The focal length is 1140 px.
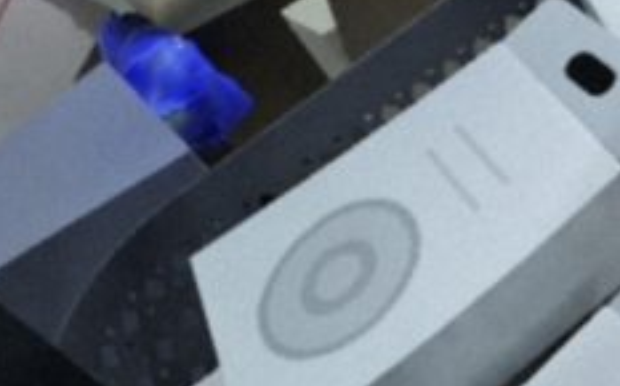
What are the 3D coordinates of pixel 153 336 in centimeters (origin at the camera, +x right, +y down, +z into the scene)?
(-5.0, 4.6, 36.3)

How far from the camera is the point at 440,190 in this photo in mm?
289

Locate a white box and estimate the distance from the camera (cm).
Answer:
(459, 187), 28.6 cm

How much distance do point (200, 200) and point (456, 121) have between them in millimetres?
94

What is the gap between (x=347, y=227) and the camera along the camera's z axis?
300mm

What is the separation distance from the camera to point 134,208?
0.679 meters

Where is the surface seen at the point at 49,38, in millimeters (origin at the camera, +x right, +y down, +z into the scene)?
(-226, -134, 1007)

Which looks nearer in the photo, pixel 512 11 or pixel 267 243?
pixel 267 243

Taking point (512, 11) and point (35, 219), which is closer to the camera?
point (512, 11)

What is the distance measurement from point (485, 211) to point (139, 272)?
0.128m

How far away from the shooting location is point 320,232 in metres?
0.305

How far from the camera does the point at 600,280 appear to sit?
0.274 m

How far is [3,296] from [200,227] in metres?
0.379

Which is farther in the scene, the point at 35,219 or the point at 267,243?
the point at 35,219

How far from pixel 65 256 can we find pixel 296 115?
0.374 meters

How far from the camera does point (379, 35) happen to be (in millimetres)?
505

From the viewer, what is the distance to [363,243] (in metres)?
0.293

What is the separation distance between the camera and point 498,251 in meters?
0.265
